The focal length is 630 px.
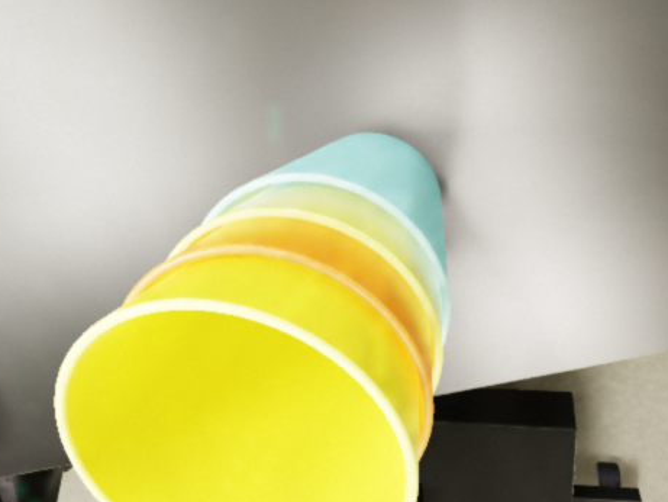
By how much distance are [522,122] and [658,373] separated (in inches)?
40.34

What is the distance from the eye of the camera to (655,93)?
8.27 inches

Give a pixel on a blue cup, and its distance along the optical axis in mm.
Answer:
(370, 170), 185 mm

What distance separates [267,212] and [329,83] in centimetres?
10.5

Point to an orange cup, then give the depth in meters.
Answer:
[415,331], 0.140 meters

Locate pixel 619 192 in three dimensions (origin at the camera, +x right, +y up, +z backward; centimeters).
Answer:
(11.1, 2.3, -23.0)

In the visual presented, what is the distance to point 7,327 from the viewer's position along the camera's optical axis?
1.138ft

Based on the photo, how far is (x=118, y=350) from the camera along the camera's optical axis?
0.15 meters

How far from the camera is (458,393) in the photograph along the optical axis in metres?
1.05

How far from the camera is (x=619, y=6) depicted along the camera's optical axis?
20.1 cm

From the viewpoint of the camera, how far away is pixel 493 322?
271mm

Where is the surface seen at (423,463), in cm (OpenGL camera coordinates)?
(15.6, -35.2, -105.4)

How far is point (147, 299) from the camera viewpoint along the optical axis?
0.408ft

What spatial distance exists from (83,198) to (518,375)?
0.689ft

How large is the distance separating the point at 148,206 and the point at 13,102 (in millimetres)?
68

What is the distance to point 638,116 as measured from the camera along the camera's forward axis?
21.5 centimetres
